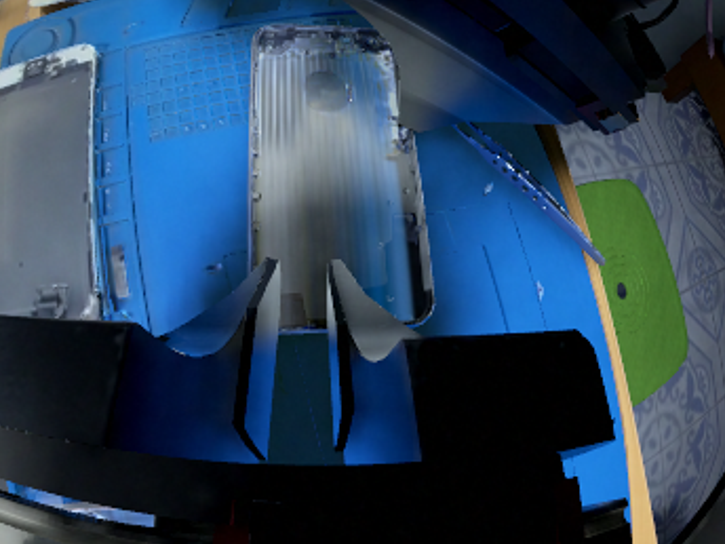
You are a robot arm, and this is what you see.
gripper to the silver tweezers near (561, 222): go left or go right? Format: JSON
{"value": "right"}
gripper to the phone screen assembly near (47, 228): go left or go right? Format: JSON
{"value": "left"}
how far do the fingers have to go forward to get to the silver tweezers near (561, 222)
Give it in centimetres. Round it. Format: JSON
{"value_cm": 4}
I'd like the distance from the camera to the phone screen assembly near (47, 228). Give it in centimetres. Round it. Format: JSON
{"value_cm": 16}
how far away is the point at (287, 228) from the camera in this shot
Give it in centimetres. Round it. Format: JSON
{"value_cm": 18}
For this frame, decide whether the end effector is aligned with the point at (287, 228) to within 5cm. Format: JSON
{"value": true}
